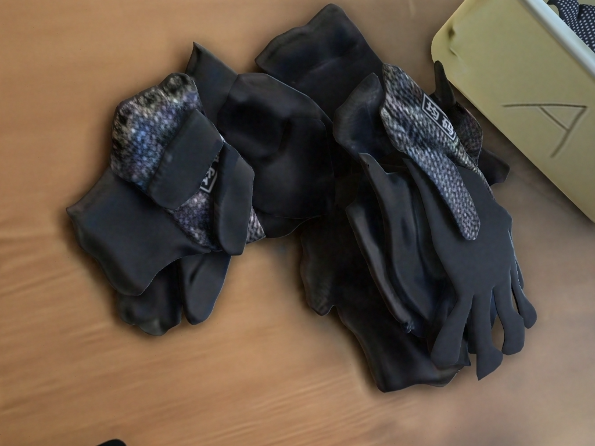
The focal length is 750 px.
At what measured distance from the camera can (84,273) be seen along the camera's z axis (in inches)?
20.27

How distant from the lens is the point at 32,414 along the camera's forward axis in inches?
19.16

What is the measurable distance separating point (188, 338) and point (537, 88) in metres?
0.32

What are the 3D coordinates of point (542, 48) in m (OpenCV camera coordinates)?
(0.172, -0.123, 0.529)

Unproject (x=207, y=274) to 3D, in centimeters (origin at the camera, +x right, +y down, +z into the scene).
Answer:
(-6.3, 3.6, 52.6)

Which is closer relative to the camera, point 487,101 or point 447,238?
point 447,238

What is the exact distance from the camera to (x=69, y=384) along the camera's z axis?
0.50 meters

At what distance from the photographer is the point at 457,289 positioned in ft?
1.75

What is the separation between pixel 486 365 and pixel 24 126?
37.9cm

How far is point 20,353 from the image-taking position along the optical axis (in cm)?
49.2

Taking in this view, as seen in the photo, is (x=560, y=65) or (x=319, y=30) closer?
(x=560, y=65)

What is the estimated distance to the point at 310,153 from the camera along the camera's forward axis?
1.792ft

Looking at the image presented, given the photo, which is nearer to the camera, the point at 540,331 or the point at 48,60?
the point at 48,60

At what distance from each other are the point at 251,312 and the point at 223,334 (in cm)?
2.5

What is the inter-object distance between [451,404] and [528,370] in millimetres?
76

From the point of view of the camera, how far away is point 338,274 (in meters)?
0.56

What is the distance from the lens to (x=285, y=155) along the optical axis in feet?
1.78

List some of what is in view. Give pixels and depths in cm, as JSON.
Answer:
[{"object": "dark grey work glove", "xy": [487, 268], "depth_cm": 54.6}, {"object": "crumpled patterned glove", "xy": [196, 178], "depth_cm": 52.1}]
